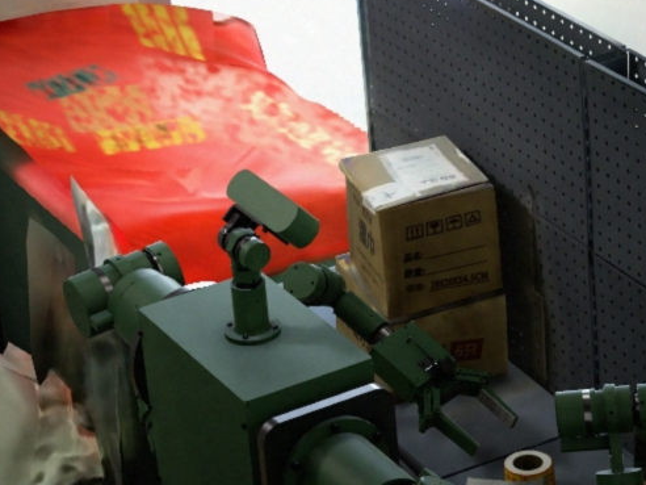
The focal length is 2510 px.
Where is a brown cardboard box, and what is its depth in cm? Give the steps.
Pixel: (399, 217)
Endpoints: (404, 144), (440, 304)
Size in the image = √((440 - 404)² + (304 - 144)²) = 164 px
Physical size ≈ 26.6 cm
Depth = focal length · physical size / size in the image = 2510 · 26.6 / 164 = 407.1 cm
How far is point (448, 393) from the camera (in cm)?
362.2
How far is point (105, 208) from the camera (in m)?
4.92
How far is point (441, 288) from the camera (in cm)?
379.4
